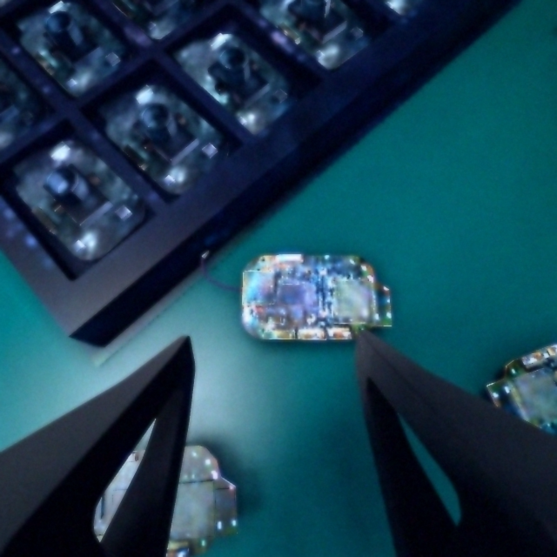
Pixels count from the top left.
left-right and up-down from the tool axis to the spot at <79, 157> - 9.1 cm left and 4.2 cm up
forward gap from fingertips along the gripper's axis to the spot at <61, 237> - 6.1 cm
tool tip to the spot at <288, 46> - 15.4 cm
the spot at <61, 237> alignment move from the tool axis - 9.4 cm left and 1.3 cm up
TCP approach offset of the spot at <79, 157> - 9.0 cm
